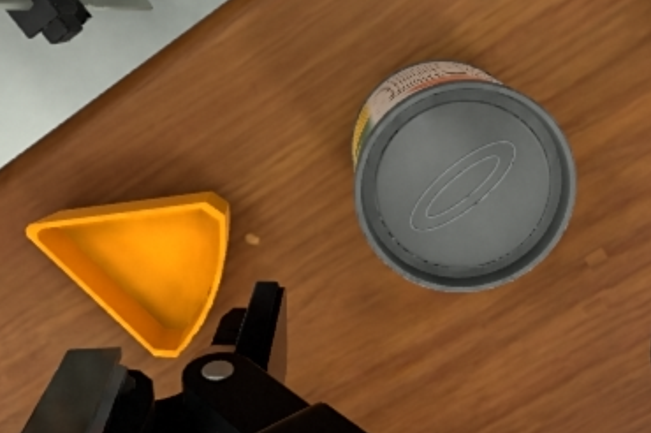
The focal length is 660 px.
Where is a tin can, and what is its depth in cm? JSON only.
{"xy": [394, 80], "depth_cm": 22.8}
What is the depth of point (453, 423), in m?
0.274
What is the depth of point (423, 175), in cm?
19.5
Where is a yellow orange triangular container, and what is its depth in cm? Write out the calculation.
Position in the image: (164, 296)
Edge pixels: (95, 299), (194, 193)
Size in pixels = √((194 − 95)² + (299 − 193)²) = 145 px
Physical size ≈ 5.3 cm
Distance from the camera = focal length × physical size / size in pixels = 660 × 5.3 / 145 = 24.1 cm
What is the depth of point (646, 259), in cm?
25.5
